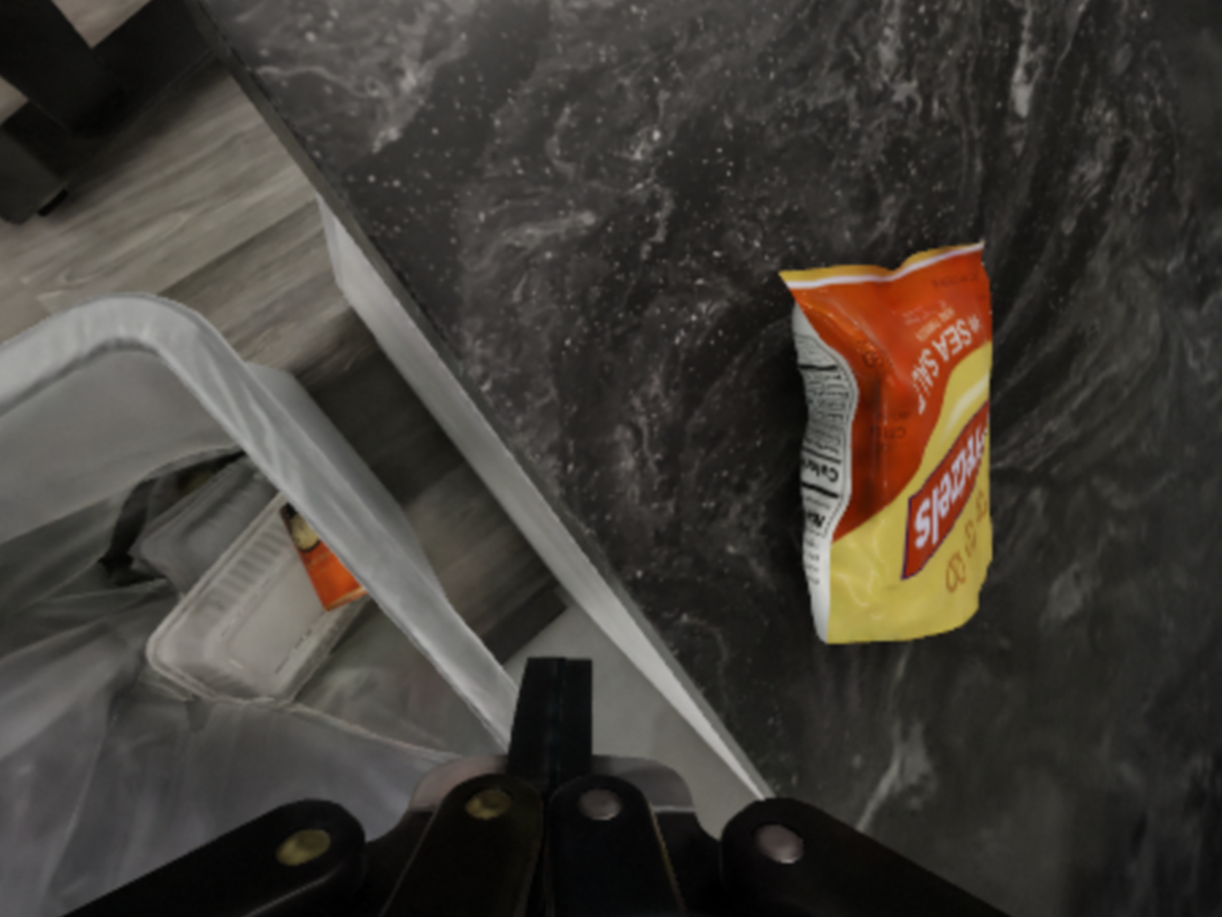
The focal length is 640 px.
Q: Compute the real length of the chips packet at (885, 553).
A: approximately 12.7 centimeters
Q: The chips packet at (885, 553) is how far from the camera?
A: approximately 20.7 centimeters
